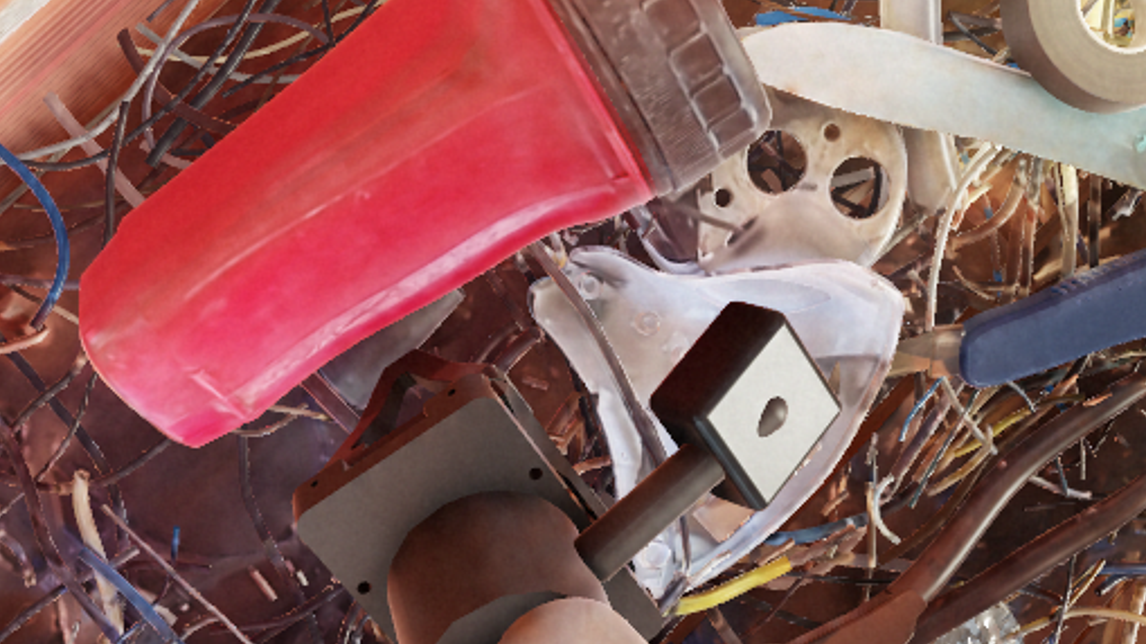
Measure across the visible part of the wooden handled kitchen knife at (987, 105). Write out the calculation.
Physical size ≈ 2.8 cm
Edge pixels: (978, 139), (999, 63)
Size in pixels = sqrt((999 - 978)^2 + (139 - 63)^2) = 79 px
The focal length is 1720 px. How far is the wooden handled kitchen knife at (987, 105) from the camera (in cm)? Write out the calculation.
Depth = focal length * physical size / size in pixels = 1720 * 2.8 / 79 = 61.0 cm
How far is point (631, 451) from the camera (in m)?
0.60
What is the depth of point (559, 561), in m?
0.45
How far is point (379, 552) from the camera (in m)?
0.47
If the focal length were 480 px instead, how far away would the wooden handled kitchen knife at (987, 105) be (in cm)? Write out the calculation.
Depth = focal length * physical size / size in pixels = 480 * 2.8 / 79 = 17.0 cm
